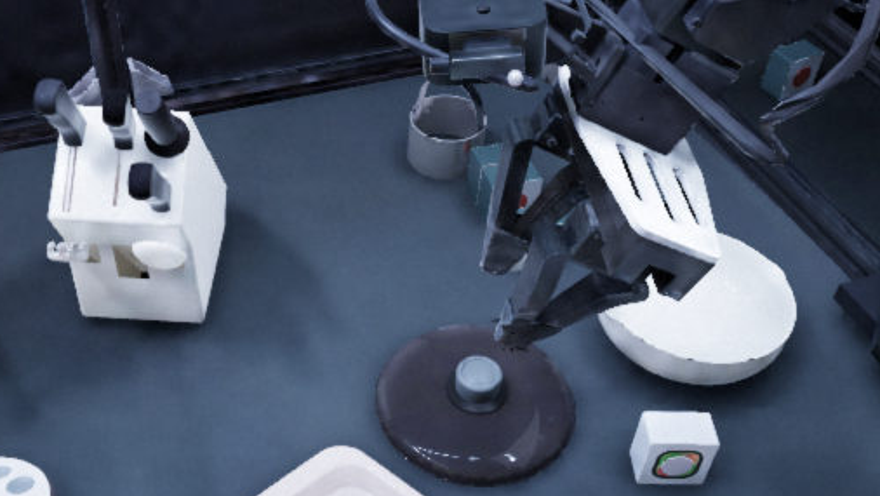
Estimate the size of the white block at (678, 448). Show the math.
Real span ≈ 4.6 cm
Opposite edges: (631, 448), (718, 448)
Span in the image = 718 − 631 = 87 px
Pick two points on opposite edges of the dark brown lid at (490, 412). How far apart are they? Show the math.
Real span ≈ 11.3 cm
Opposite edges: (382, 368), (568, 444)
Span in the image = √((568 − 382)² + (444 − 368)²) = 201 px
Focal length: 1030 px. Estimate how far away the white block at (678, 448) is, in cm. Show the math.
Distance from the camera = focal length × real span / span in the image = 1030 × 4.6 / 87 = 54.5 cm
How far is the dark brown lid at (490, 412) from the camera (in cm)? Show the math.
Distance from the camera = focal length × real span / span in the image = 1030 × 11.3 / 201 = 57.9 cm
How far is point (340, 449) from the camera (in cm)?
55.1
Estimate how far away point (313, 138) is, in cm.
76.6
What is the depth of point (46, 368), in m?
0.60
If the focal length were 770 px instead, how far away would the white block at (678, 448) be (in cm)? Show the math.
Distance from the camera = focal length × real span / span in the image = 770 × 4.6 / 87 = 40.7 cm
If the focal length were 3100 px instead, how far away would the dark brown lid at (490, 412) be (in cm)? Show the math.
Distance from the camera = focal length × real span / span in the image = 3100 × 11.3 / 201 = 174.3 cm
